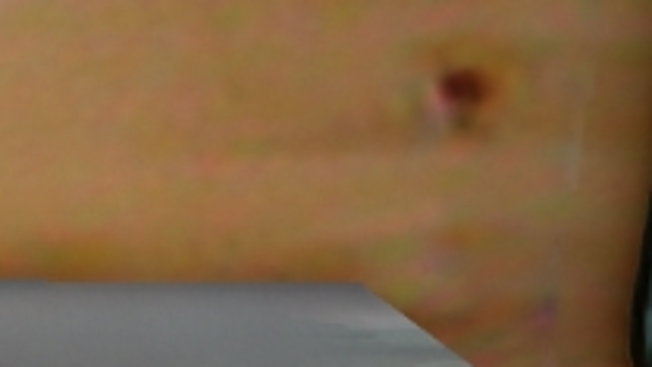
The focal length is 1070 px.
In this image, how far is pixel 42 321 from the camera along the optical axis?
0.693 ft

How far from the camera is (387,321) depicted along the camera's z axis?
0.743ft

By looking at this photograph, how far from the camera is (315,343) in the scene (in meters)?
0.201

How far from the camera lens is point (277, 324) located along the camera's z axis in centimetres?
21.8

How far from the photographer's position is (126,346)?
7.50 inches

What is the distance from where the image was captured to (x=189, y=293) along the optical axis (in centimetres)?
25.4

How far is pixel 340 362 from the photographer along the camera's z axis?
186mm
